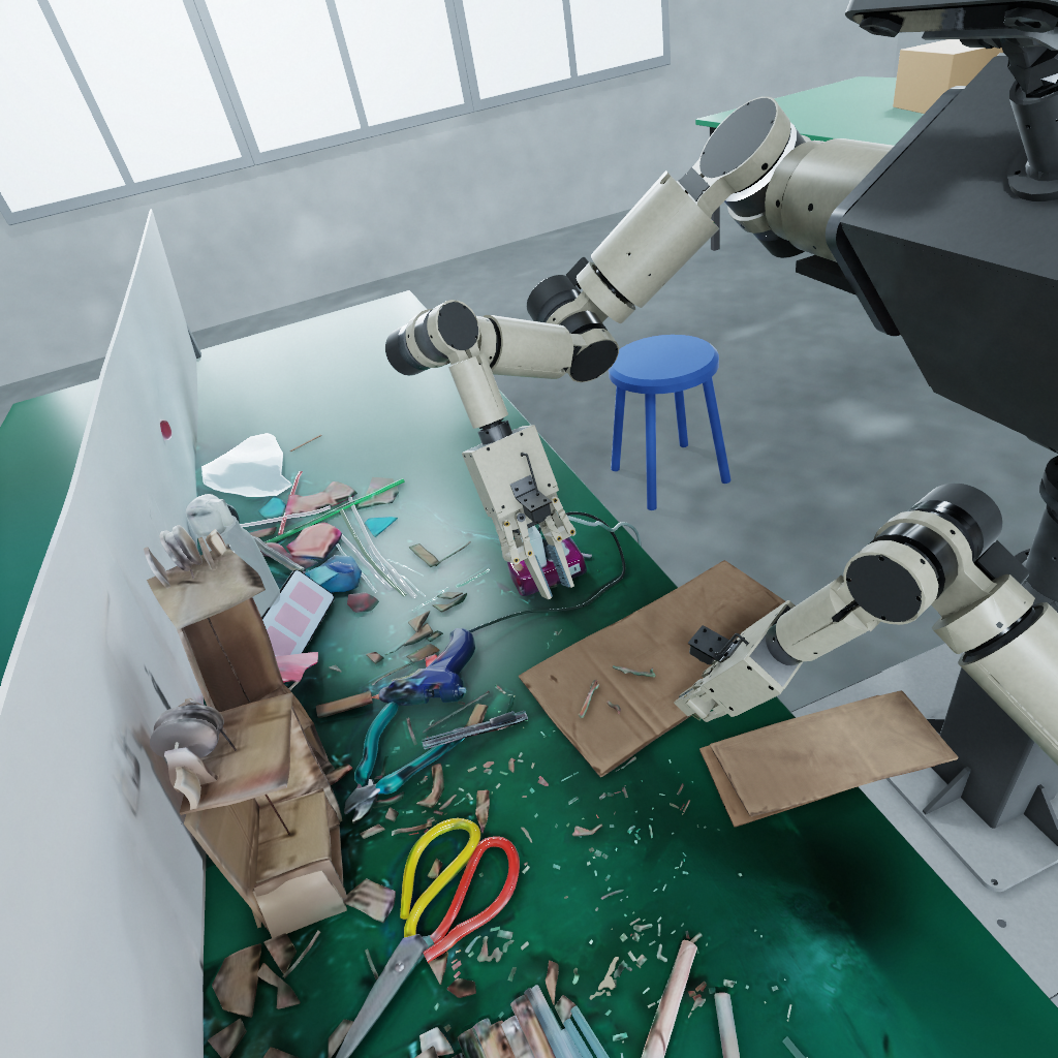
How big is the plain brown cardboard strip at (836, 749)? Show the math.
Real size: about 22.6 cm
Edges: (729, 780), (929, 723)
Size in pixels = sqrt((929 - 729)^2 + (780 - 723)^2) = 208 px
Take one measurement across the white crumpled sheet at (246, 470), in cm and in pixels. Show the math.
Real size: about 16.3 cm
Edges: (204, 483), (281, 460)
Size in pixels = sqrt((281 - 204)^2 + (483 - 460)^2) = 80 px
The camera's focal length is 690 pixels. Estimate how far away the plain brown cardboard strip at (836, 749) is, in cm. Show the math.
Distance from the camera = focal length * real size / size in pixels = 690 * 22.6 / 208 = 75.0 cm
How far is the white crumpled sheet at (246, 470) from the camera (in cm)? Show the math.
Distance from the camera = focal length * real size / size in pixels = 690 * 16.3 / 80 = 140.6 cm
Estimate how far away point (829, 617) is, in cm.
51.1
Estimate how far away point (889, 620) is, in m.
0.486
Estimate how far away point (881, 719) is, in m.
0.754
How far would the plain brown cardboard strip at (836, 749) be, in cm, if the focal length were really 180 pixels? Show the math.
Distance from the camera = focal length * real size / size in pixels = 180 * 22.6 / 208 = 19.6 cm
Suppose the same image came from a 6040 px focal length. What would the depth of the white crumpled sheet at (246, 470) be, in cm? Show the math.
Distance from the camera = focal length * real size / size in pixels = 6040 * 16.3 / 80 = 1230.7 cm
